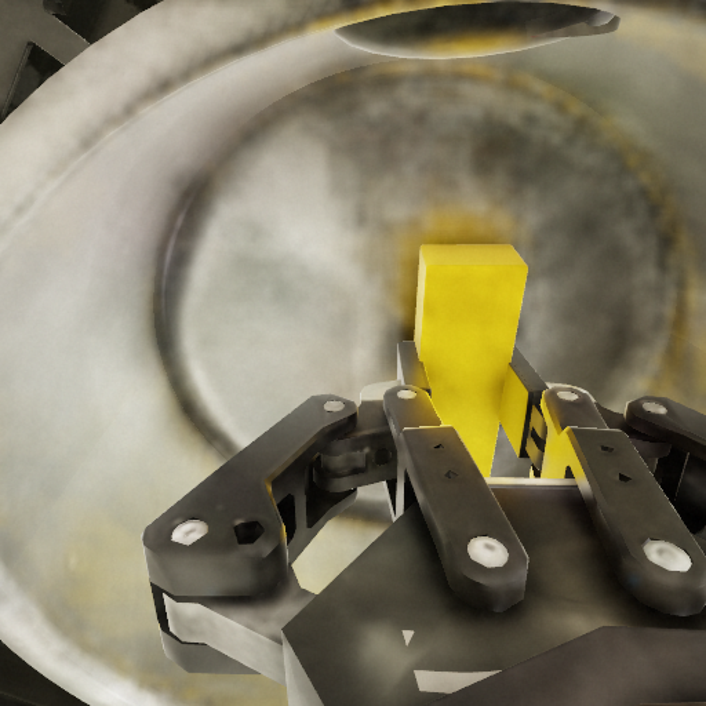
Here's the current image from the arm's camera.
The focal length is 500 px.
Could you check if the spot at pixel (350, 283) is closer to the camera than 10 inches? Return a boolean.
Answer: true
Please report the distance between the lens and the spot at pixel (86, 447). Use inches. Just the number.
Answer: 5.3
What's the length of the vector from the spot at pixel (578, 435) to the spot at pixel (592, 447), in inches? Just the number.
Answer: 0.2
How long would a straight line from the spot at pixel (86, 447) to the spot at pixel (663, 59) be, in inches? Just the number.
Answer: 6.0
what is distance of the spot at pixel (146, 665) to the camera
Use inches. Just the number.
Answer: 5.2
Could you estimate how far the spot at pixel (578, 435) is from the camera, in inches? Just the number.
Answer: 4.0
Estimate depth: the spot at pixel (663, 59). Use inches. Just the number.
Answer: 3.2
